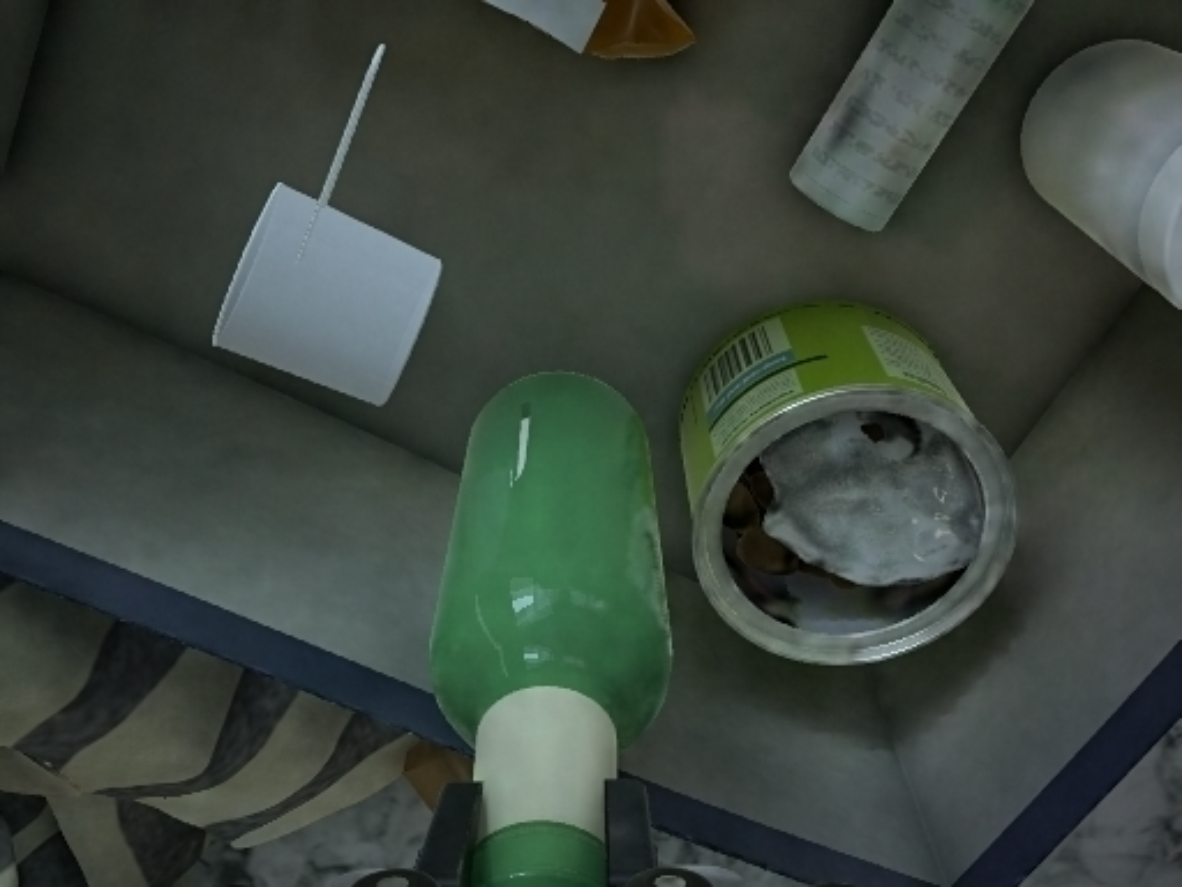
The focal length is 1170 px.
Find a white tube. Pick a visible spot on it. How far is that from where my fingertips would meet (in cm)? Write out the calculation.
Where the fingertips would meet: pixel (544, 841), depth: about 19.2 cm
White tube: pixel (922, 98), depth: about 28.3 cm
Ahead = object depth - fingertip depth = 28.3 - 19.2 = 9.1 cm
Right of the fingertips: about 8.7 cm
Down from the fingertips: about -14.8 cm
Straight-line distance = sqrt(ahead^2 + right^2 + down^2) = sqrt(9.1^2 + 8.7^2 + (-14.8)^2) = 19.4 cm
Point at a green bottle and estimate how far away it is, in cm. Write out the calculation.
Pixel: (564, 610)
Edge pixels: (432, 629), (668, 629)
Size in the image = 668 - 432 = 236 px
True size: about 4.5 cm
Distance from the camera = focal length * true size / size in the image = 1170 * 4.5 / 236 = 22.3 cm
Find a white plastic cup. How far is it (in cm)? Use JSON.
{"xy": [375, 285], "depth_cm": 29.6}
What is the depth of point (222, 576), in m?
0.27
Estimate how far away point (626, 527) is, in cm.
24.0
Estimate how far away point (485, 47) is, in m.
0.30
